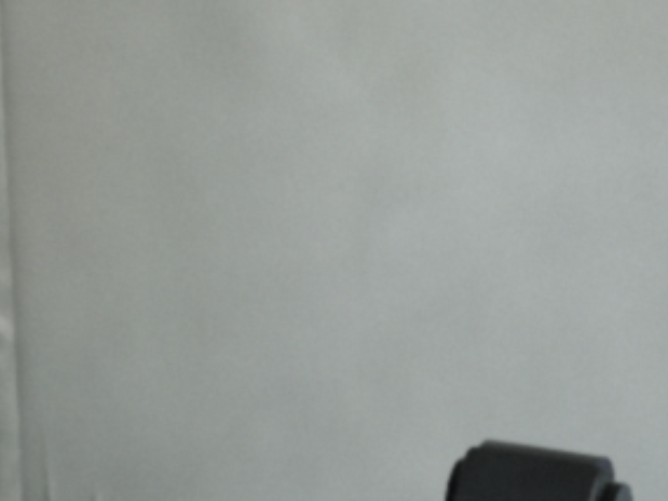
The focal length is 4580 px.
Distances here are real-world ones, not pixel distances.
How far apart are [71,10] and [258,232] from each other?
0.170m

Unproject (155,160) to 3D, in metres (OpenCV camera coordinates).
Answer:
(-0.104, -0.053, 2.686)

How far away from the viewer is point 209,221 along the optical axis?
2.688 m

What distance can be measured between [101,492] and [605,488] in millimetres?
677

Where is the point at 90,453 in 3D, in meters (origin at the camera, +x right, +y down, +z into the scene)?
(-0.148, 0.123, 2.786)

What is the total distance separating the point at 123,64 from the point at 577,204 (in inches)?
11.21

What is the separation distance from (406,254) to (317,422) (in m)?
0.132

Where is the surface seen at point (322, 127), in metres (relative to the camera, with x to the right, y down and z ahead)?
(-0.007, -0.071, 2.633)

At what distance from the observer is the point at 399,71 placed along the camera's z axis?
102.35 inches

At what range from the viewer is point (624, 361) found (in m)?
2.616

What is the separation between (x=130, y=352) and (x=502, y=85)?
31.5 centimetres

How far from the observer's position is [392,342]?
2.671 meters

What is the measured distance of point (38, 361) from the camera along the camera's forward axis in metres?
2.774

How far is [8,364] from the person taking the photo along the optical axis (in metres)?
2.781

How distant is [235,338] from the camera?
2.712 meters

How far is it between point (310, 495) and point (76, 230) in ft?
0.693

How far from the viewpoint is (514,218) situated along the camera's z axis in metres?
2.608

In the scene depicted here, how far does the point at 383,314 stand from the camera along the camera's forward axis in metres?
2.666
